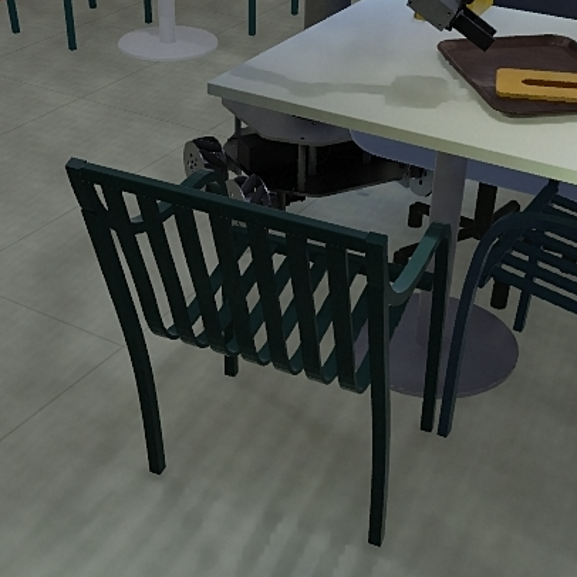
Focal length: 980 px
- What distance separates the green chair seen at column 485, row 253 from the camera in meters? Answer in JSON.
- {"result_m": 1.90}
- If you stretched a string from pixel column 557, row 277 straight to the green chair seen at column 485, row 253, how long would it be in meters? Answer in JSON.
- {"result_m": 0.20}
- How much distance separates the camera from pixel column 506, row 0 in meters? Answer in JSON.
- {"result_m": 2.64}
- Report the depth value at pixel column 282, row 357. (in meters) Answer in JSON.
- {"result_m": 1.66}
- Is pixel column 375, row 168 located more distant from the camera compared to pixel column 557, row 277? Answer in JSON.
- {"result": true}
- closest to cam between pixel column 454, row 66 and pixel column 270, row 346? Answer in JSON.
- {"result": "pixel column 270, row 346"}
- How far is pixel column 506, row 0 away from pixel column 282, row 357 in meters? Answer in JSON.
- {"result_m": 1.44}
